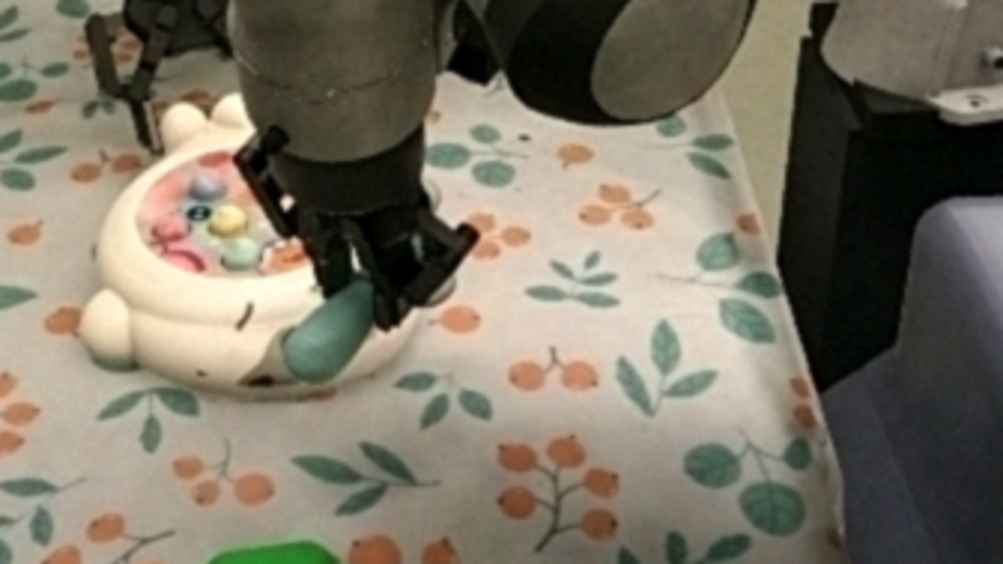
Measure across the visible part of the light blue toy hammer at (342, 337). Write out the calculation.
True size ≈ 3.1 cm
Opposite edges: (315, 310), (357, 353)
Size in pixels = √((357 - 315)² + (353 - 310)²) = 60 px
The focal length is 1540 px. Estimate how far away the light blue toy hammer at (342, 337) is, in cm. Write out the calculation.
Depth = focal length · true size / size in pixels = 1540 · 3.1 / 60 = 79.6 cm
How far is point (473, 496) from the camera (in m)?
0.815
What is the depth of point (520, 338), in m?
0.924
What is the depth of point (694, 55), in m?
0.552
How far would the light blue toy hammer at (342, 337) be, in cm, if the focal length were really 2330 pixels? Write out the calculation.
Depth = focal length · true size / size in pixels = 2330 · 3.1 / 60 = 120.4 cm
